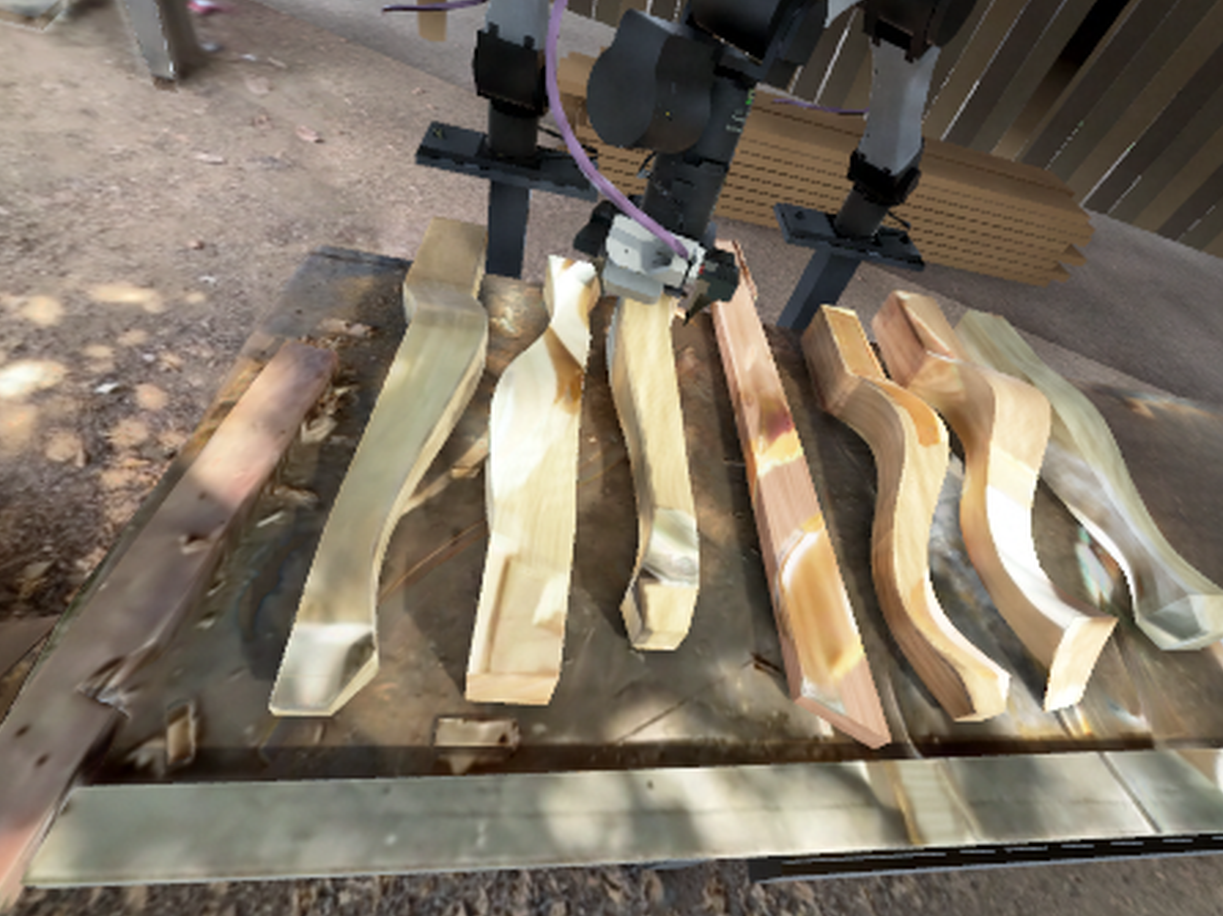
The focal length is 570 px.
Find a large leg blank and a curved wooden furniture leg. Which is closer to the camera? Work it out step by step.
Large leg blank: pixel (549, 426), depth ~ 39.7 cm
Curved wooden furniture leg: pixel (887, 415), depth ~ 52.4 cm
Comparison: 39.7 < 52.4
Closer to the camera: large leg blank
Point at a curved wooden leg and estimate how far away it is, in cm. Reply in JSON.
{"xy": [662, 593], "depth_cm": 35.8}
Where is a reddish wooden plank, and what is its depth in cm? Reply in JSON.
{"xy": [843, 689], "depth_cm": 37.3}
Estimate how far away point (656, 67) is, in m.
0.33
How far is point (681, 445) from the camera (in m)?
0.46
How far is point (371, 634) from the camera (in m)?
0.30
